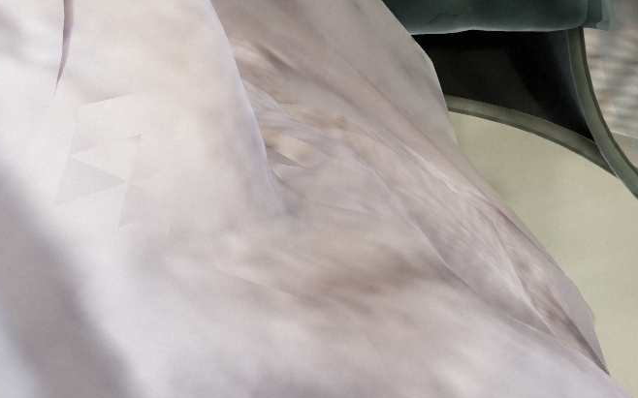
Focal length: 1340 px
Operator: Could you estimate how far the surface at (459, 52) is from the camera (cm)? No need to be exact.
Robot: 64 cm.
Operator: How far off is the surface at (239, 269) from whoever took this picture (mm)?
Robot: 136 mm.
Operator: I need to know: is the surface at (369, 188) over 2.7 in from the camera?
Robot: Yes.
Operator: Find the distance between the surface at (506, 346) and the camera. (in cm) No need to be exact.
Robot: 13 cm.
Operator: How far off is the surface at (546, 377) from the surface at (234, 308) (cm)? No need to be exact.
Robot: 3 cm.
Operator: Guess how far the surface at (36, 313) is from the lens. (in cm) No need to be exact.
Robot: 14 cm.
